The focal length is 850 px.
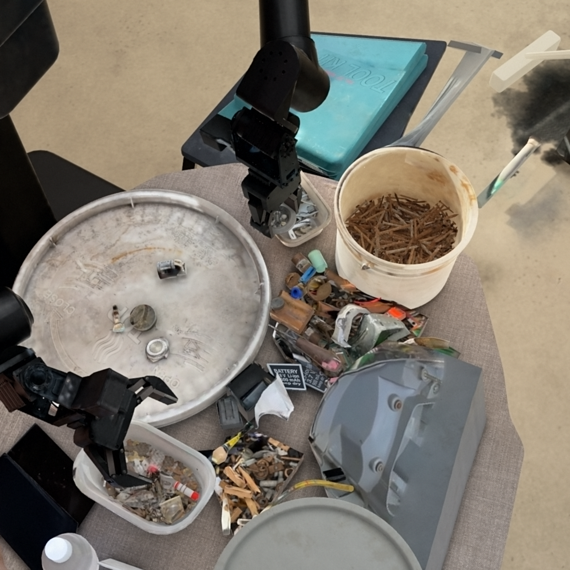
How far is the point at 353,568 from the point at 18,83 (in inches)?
31.19

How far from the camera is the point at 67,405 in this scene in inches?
40.05

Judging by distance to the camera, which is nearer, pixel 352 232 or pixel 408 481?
pixel 408 481

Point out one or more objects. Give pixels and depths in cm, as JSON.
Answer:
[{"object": "round cap", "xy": [140, 317], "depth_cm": 139.9}]

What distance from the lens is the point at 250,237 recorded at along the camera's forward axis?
146.6 centimetres

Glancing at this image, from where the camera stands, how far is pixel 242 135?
1.24 m

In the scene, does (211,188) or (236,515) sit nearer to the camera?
(236,515)

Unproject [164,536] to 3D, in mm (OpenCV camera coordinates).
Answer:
(-182, 378, 1277)

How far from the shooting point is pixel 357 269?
4.443ft

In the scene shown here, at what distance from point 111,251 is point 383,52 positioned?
0.81 m

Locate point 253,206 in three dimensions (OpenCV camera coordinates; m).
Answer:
(-0.049, -0.123, 1.334)

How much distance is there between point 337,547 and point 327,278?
1.604ft

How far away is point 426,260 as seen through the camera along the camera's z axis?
1.39m

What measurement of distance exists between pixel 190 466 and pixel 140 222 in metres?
0.45

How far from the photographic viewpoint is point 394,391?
4.203ft

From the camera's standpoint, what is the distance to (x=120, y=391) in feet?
3.23

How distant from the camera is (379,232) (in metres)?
1.40

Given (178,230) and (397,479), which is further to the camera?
(178,230)
